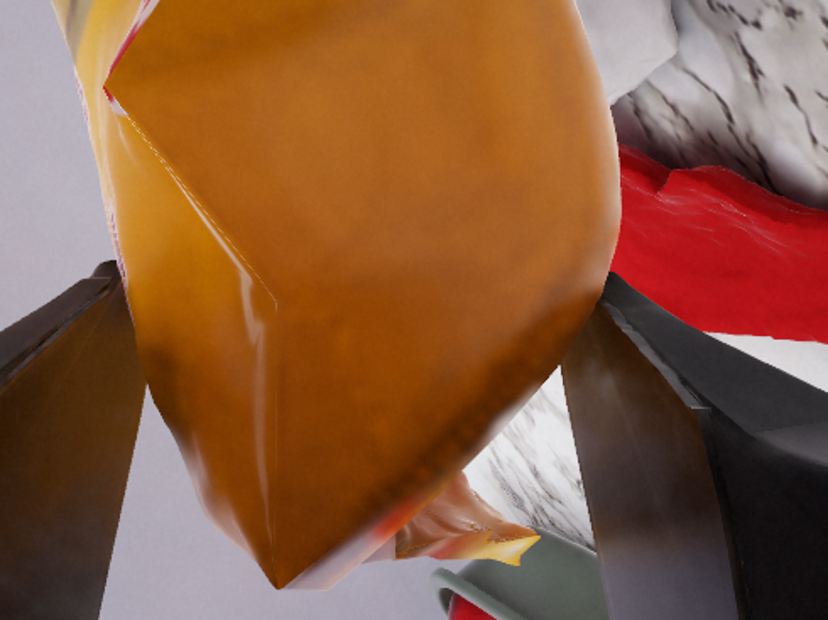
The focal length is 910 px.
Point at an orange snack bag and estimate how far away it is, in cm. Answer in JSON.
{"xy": [222, 17], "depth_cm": 9.9}
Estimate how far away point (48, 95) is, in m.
0.49
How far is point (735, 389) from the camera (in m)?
0.09
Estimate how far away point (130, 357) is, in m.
0.14
